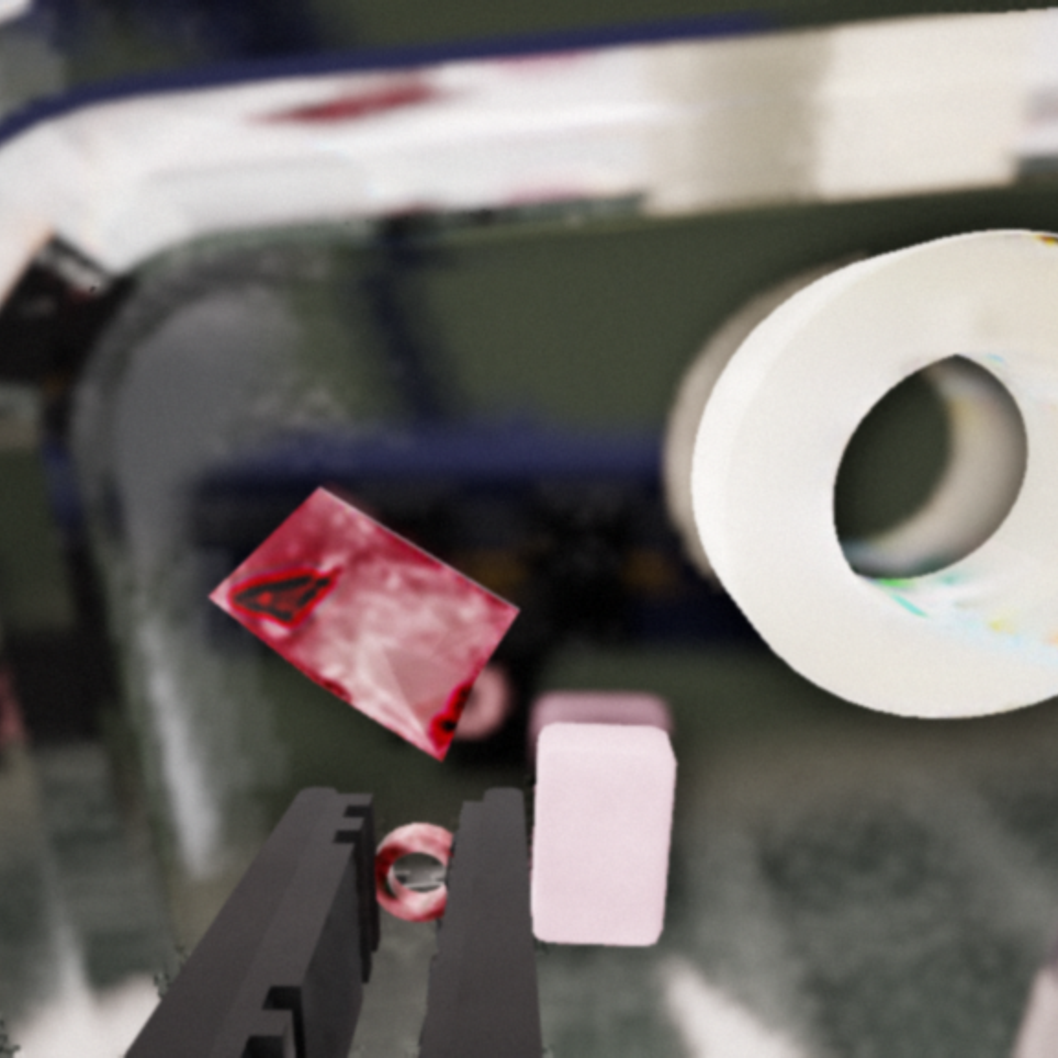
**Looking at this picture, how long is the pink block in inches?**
1.0 inches.

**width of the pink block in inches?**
0.6 inches.

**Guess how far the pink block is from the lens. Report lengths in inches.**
3.7 inches.

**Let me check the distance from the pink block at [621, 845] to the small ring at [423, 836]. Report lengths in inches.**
1.1 inches.

